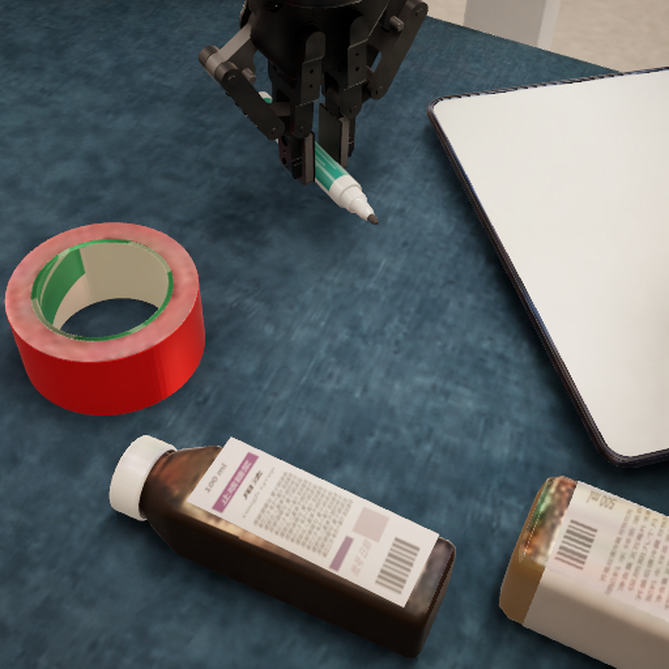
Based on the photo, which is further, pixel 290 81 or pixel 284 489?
pixel 290 81

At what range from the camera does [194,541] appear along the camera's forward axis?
444 millimetres

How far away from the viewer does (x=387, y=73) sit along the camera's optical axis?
54.5cm

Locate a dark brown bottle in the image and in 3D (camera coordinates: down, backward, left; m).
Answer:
[332,554], at (0.096, -0.423, 0.001)

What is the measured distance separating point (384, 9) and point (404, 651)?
32.3 centimetres

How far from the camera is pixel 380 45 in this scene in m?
0.541

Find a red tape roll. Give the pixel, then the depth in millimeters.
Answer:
(101, 374), 495 millimeters

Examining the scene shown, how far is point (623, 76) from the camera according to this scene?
27.45 inches

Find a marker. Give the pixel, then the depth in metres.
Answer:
(335, 188), 0.557 metres

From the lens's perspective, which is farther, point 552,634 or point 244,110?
point 244,110

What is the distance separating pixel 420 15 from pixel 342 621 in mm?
318

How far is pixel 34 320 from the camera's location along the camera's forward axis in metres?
0.503

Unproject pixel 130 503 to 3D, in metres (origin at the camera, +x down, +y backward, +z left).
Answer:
(0.079, -0.455, 0.095)

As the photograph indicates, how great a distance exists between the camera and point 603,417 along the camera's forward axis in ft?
1.645

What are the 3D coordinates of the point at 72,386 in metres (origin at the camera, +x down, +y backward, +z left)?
(0.027, -0.504, 0.135)

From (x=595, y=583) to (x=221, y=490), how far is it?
16.7cm

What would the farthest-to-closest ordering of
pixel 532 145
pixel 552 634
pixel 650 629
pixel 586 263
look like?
pixel 532 145 → pixel 586 263 → pixel 552 634 → pixel 650 629

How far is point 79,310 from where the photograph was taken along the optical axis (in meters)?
0.570

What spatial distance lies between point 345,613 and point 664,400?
0.206 m

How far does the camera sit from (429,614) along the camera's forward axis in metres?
0.410
